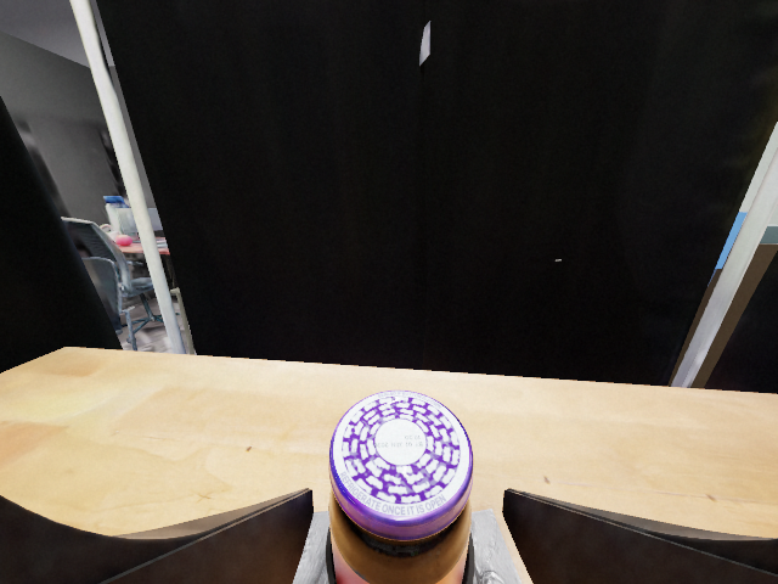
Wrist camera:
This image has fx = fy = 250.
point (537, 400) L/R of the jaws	right
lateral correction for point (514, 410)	right
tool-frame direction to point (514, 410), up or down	down
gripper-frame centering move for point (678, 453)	right 289 mm, then down 109 mm
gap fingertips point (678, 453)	339 mm
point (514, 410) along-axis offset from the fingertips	194 mm
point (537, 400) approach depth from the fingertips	210 mm
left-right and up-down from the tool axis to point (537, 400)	right 185 mm, then down 96 mm
